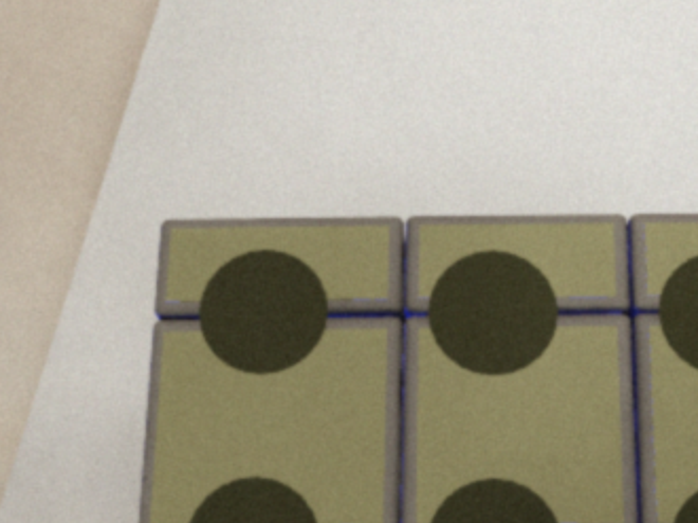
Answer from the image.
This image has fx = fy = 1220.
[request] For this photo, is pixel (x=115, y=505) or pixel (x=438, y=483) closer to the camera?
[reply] Pixel (x=438, y=483)
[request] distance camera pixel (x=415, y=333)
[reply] 10.2 centimeters
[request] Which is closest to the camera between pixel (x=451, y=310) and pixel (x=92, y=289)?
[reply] Pixel (x=451, y=310)
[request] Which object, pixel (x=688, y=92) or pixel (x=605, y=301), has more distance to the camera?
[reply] Pixel (x=688, y=92)
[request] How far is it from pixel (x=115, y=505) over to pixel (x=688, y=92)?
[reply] 9.5 centimeters
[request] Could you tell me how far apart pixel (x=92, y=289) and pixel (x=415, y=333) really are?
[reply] 7.6 centimeters
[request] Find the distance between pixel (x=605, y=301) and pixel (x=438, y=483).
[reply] 2.1 centimeters
